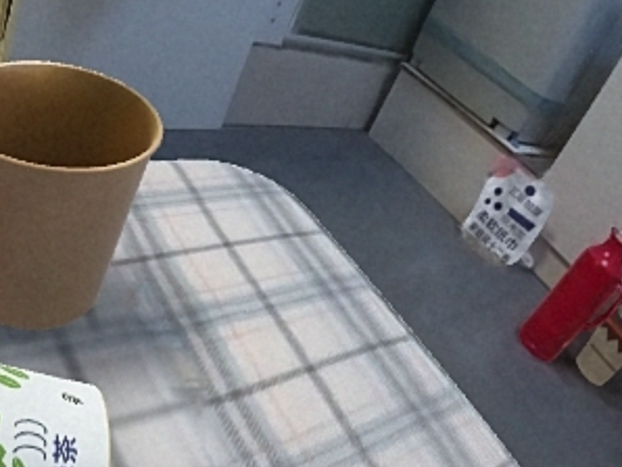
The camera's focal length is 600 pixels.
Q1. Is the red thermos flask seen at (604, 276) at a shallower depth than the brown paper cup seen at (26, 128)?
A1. No

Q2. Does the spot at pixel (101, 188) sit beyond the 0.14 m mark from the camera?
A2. Yes

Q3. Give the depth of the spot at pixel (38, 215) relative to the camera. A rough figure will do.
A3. About 0.20 m.

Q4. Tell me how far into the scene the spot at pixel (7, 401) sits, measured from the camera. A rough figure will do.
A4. Around 0.15 m.

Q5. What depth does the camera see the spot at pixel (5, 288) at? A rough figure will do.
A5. Approximately 0.22 m.

